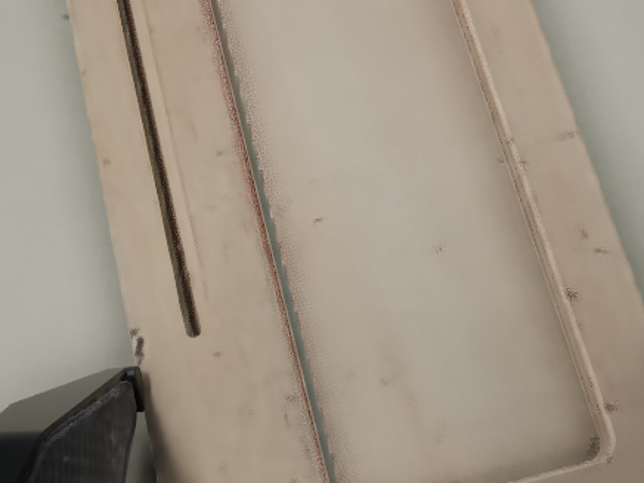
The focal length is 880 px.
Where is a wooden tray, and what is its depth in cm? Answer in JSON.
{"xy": [350, 120], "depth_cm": 12.2}
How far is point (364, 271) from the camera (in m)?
0.116
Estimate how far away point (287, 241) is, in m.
0.117
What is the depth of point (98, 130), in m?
0.117
